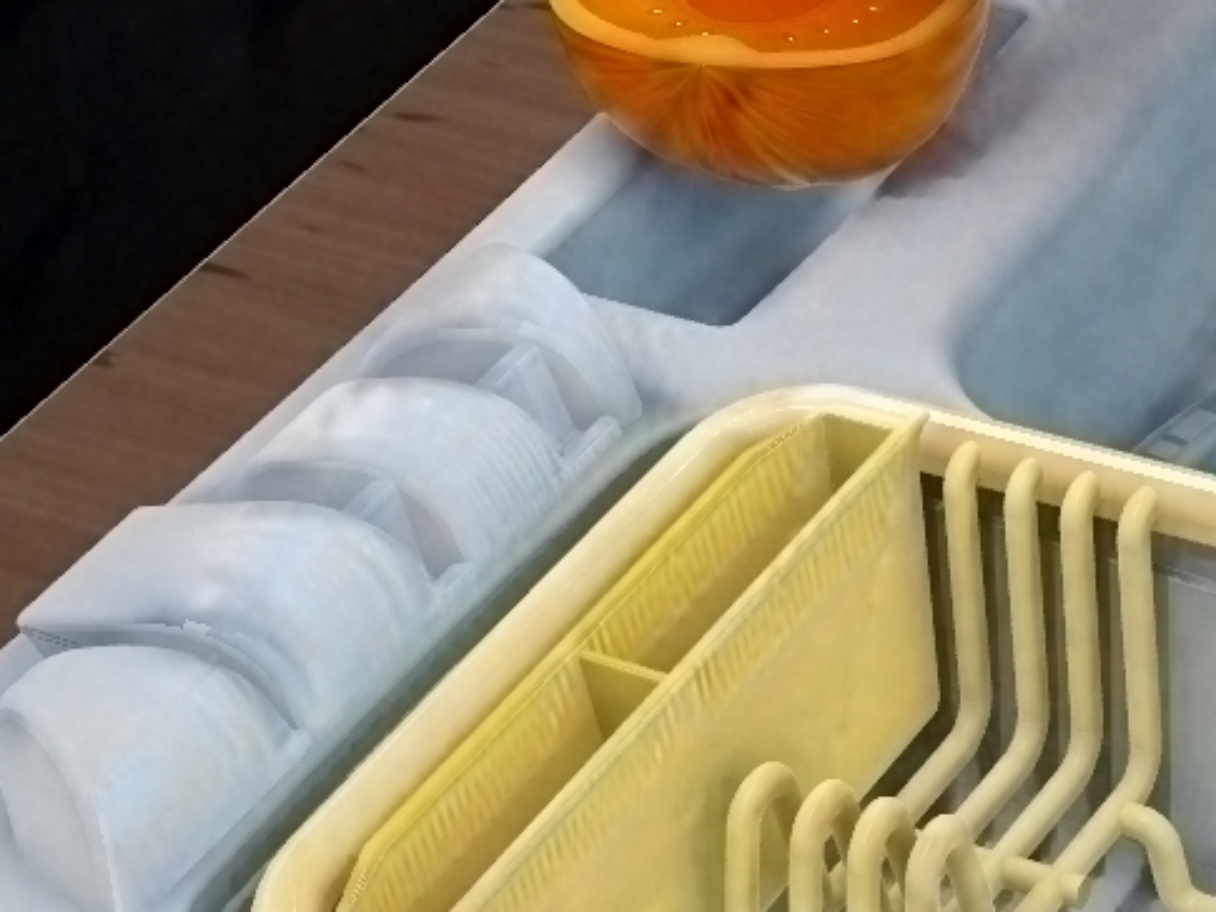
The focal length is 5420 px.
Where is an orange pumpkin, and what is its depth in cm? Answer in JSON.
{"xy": [660, 46], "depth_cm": 74.7}
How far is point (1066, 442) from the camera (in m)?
0.693
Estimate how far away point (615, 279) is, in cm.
77.1
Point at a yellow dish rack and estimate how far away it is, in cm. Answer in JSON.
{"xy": [778, 580], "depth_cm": 67.4}
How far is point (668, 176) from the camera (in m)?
0.779
